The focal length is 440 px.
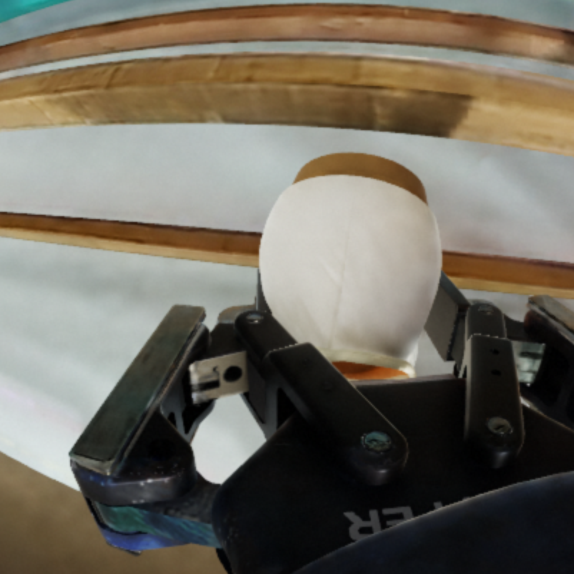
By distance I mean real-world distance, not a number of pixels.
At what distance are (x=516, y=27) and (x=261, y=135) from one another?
0.971 feet

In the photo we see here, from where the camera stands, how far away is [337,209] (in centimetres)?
12.0

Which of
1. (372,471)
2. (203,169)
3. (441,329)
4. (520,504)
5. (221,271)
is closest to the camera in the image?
(520,504)

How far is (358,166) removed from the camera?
0.133 metres

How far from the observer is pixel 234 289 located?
15.97 inches

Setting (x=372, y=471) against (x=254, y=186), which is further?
(x=254, y=186)

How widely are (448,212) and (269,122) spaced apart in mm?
252

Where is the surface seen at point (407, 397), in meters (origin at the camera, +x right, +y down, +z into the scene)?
(0.027, 0.025, 0.095)

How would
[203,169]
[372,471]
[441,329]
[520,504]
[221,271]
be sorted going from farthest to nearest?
[203,169], [221,271], [441,329], [372,471], [520,504]

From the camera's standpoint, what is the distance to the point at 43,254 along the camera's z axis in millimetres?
468

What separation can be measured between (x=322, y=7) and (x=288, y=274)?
0.379 metres

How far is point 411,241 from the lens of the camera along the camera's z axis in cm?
11.9

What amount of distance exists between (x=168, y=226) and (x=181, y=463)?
28.4cm

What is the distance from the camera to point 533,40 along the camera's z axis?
13.30 inches

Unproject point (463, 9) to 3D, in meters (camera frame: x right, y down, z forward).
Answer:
(0.234, -0.349, 0.451)

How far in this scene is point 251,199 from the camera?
17.00 inches

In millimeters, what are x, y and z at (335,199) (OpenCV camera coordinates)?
(14, -25, 123)

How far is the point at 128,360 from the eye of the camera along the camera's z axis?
0.406 metres

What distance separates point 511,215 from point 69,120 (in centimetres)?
36.2

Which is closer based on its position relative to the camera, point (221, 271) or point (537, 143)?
point (537, 143)

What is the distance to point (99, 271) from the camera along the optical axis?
44.4 cm

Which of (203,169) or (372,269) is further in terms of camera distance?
(203,169)

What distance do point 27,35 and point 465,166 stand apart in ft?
2.734
